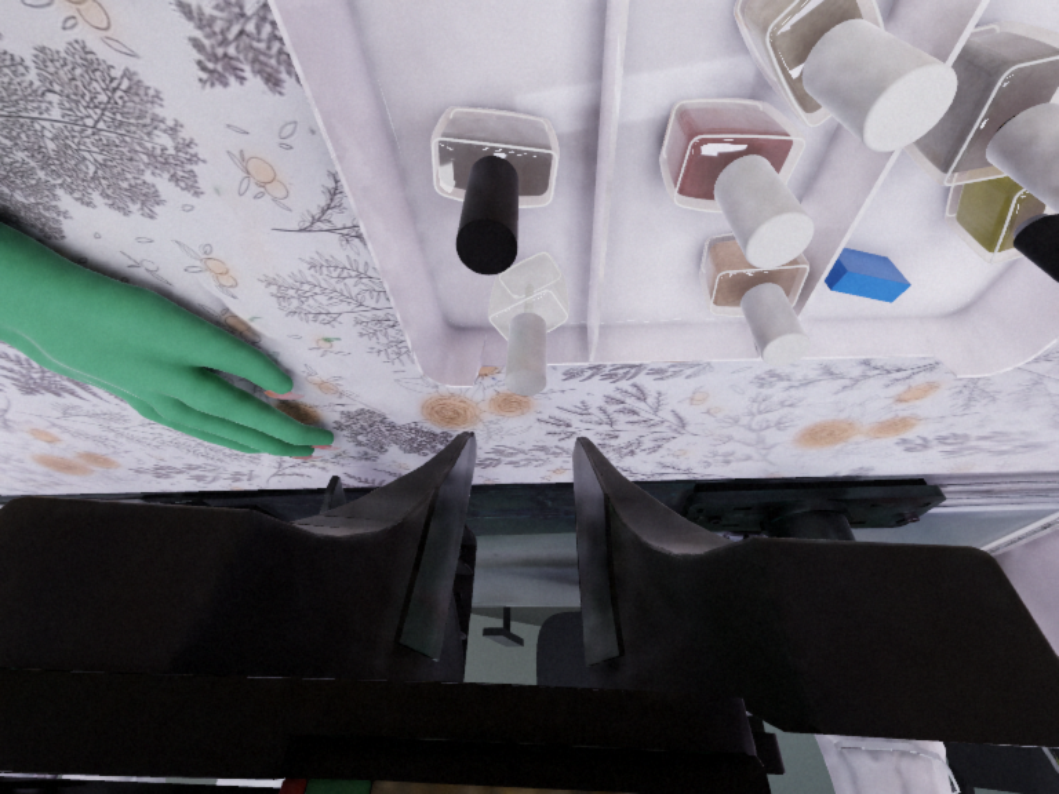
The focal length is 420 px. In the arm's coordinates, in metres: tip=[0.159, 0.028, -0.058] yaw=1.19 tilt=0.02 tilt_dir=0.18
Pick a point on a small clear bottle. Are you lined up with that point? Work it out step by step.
Small clear bottle: at (548, 301)
Going straight down, the gripper lands at: (524, 389)
Error right in the image ≈ 0.009 m
Error up in the image ≈ 0.013 m
Image right, in the arm's axes = (cos(yaw), sin(yaw)) = (cos(1.19), sin(1.19)) = (0.372, 0.928)
Image up, in the arm's axes = (-sin(yaw), cos(yaw)) = (-0.928, 0.372)
Move = error right × image right + error up × image up = 0.009 × (0.372, 0.928) + 0.013 × (-0.928, 0.372) = (-0.009, 0.013) m
Goal = tip + move = (0.159, 0.028) + (-0.009, 0.013) = (0.150, 0.041) m
Distance to move = √((-0.009)² + 0.013²) = 0.016 m
Lined up (within 0.02 m)? 0.016 < 0.02, so yes
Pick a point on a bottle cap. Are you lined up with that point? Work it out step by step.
Bottle cap: at (519, 374)
Going straight down, the gripper lands at: (524, 389)
Error right in the image ≈ -0.001 m
Error up in the image ≈ 0.008 m
Image right, in the arm's axes = (cos(yaw), sin(yaw)) = (cos(1.19), sin(1.19)) = (0.372, 0.928)
Image up, in the arm's axes = (-sin(yaw), cos(yaw)) = (-0.928, 0.372)
Move = error right × image right + error up × image up = -0.001 × (0.372, 0.928) + 0.008 × (-0.928, 0.372) = (-0.008, 0.002) m
Goal = tip + move = (0.159, 0.028) + (-0.008, 0.002) = (0.151, 0.030) m
Distance to move = √((-0.008)² + 0.002²) = 0.008 m
Lined up (within 0.02 m)? 0.008 < 0.02, so yes
